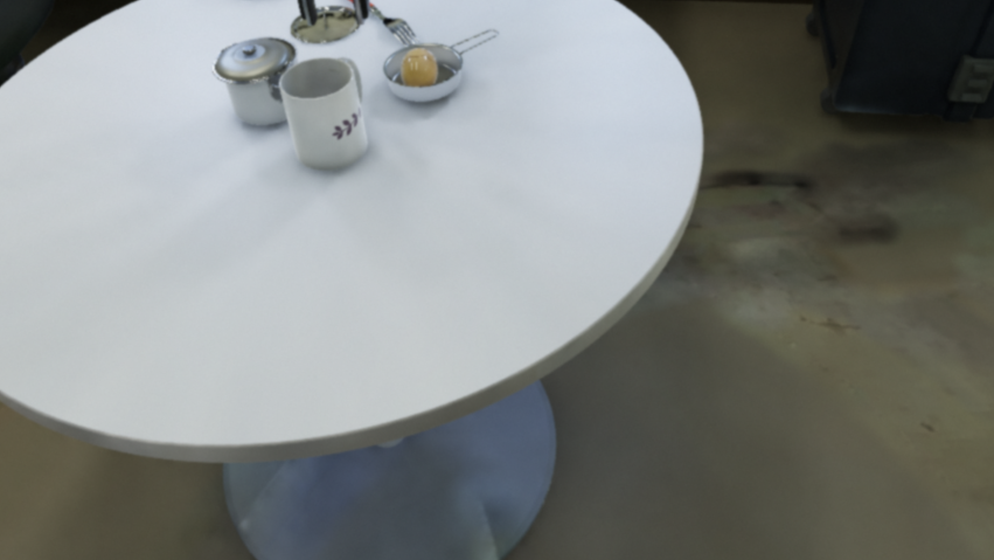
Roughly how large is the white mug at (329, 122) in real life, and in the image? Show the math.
Real size ≈ 12.5 cm
Edges: (314, 58), (341, 168)
Apparent size = √((341 - 314)² + (168 - 58)²) = 113 px
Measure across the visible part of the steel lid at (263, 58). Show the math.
Real size ≈ 9.5 cm
Edges: (212, 69), (292, 53)
Apparent size = √((292 - 212)² + (69 - 53)²) = 82 px
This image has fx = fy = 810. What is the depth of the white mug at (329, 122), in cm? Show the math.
Depth = focal length × real size / apparent size = 810 × 12.5 / 113 = 89.6 cm
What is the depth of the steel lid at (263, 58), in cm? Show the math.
Depth = focal length × real size / apparent size = 810 × 9.5 / 82 = 93.8 cm
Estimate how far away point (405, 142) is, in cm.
93.7
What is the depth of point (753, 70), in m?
2.25
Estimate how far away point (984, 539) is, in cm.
127.6
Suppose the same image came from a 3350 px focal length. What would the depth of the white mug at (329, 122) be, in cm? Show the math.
Depth = focal length × real size / apparent size = 3350 × 12.5 / 113 = 370.6 cm
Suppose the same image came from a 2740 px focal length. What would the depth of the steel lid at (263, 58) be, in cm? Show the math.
Depth = focal length × real size / apparent size = 2740 × 9.5 / 82 = 317.4 cm
